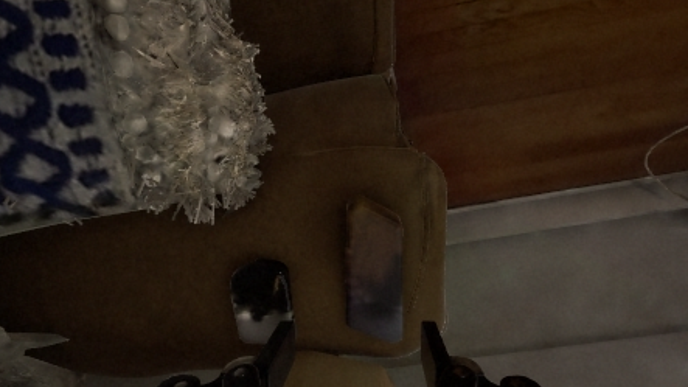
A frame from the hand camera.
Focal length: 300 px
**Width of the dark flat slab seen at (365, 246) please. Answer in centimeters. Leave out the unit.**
4.3

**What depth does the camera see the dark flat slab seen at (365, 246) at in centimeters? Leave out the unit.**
22.4

